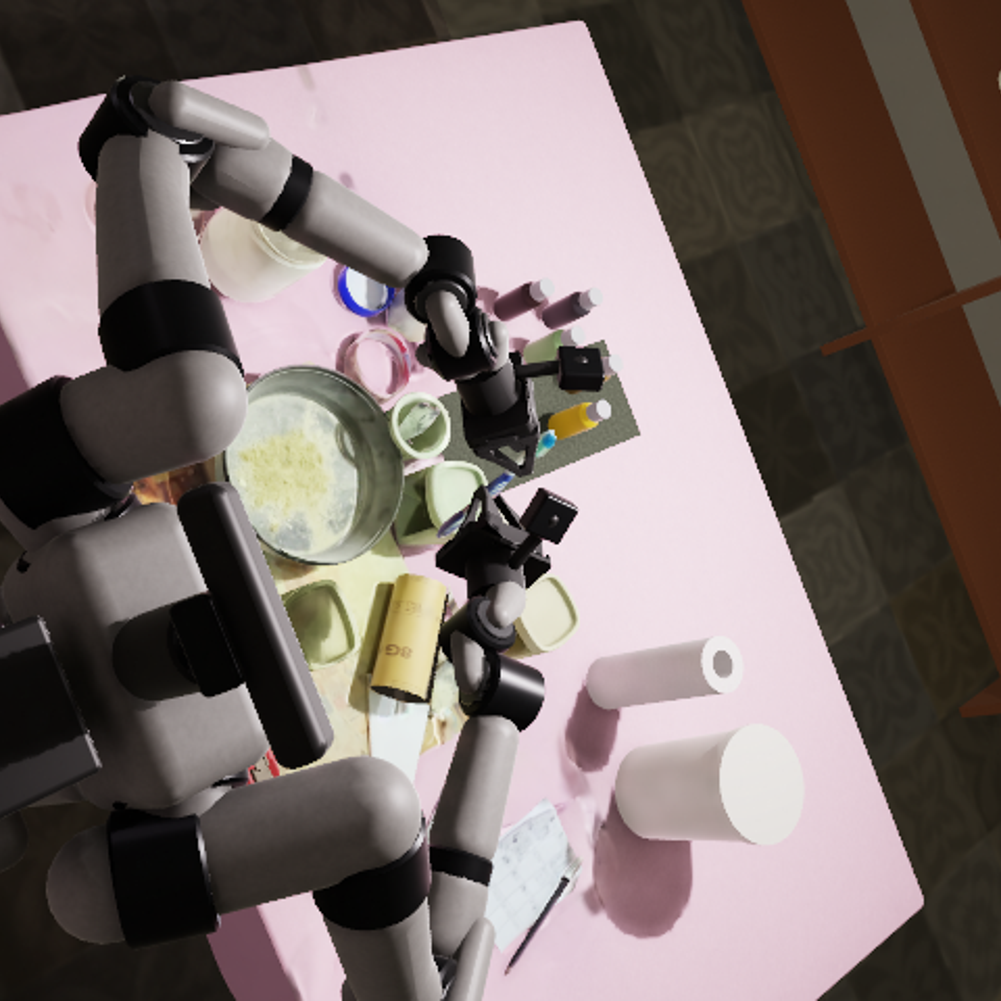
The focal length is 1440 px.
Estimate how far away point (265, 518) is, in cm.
162.3
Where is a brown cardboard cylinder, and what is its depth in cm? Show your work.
Pixel: (405, 637)
Edge pixels: (398, 700), (429, 578)
Apparent size = √((429 - 398)² + (700 - 578)²) = 126 px
Real size ≈ 14.8 cm
Depth = focal length · real size / apparent size = 1440 · 14.8 / 126 = 169.1 cm
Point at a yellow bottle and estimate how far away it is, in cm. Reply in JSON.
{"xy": [578, 424], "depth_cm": 185.7}
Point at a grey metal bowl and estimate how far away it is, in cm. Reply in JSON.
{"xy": [376, 501], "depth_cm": 168.8}
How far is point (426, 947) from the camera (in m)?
1.091
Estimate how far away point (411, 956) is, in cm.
107.2
